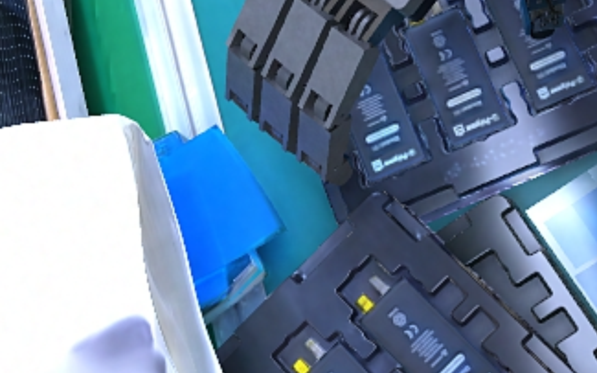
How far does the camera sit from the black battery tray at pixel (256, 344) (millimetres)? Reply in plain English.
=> I'd say 934 mm.
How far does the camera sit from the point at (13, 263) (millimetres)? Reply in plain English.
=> I'd say 649 mm.
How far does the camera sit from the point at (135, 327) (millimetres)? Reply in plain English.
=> I'd say 624 mm.
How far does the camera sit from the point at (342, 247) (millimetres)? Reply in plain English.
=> I'd say 934 mm.
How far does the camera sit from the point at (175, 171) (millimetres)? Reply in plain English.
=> I'd say 977 mm.
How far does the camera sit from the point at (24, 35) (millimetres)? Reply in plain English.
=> I'd say 809 mm.
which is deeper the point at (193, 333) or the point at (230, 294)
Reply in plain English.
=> The point at (230, 294) is farther.
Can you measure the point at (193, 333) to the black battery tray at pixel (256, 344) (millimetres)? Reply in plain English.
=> Around 206 mm.
